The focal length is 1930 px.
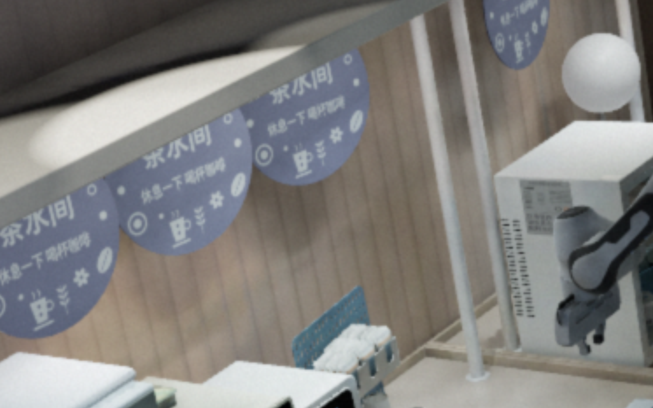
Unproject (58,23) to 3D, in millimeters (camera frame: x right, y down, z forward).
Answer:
(-502, -338, 3617)

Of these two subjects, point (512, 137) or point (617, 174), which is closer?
point (617, 174)

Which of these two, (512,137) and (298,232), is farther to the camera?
(512,137)

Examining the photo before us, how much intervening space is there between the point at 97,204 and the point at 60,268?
138 mm

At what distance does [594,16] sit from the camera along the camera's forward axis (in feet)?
16.815

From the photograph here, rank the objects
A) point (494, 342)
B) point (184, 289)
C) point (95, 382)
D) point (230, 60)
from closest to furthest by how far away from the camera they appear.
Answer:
point (95, 382) < point (230, 60) < point (184, 289) < point (494, 342)

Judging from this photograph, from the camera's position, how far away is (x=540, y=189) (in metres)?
4.257

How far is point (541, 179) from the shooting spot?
4.244 m

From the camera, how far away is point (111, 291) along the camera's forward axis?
3763mm

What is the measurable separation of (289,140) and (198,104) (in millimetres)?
768

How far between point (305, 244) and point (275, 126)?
1.220ft

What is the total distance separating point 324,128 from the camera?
4033 millimetres

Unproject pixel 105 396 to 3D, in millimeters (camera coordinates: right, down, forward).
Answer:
(-363, 317, 3165)

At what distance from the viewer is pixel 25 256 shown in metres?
3.405

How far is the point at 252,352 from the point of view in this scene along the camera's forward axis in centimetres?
410.8

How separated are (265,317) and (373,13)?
0.837 metres

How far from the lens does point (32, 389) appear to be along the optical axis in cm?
319.8

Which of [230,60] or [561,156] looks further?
[561,156]

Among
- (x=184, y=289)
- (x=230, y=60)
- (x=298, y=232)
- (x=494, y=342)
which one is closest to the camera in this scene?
(x=230, y=60)

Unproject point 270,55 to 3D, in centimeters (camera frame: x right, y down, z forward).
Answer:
(-9.9, -26.3, 341.7)

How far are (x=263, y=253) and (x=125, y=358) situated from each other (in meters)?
0.456

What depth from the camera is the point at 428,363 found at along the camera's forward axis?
4552mm

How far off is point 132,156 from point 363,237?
1349 mm
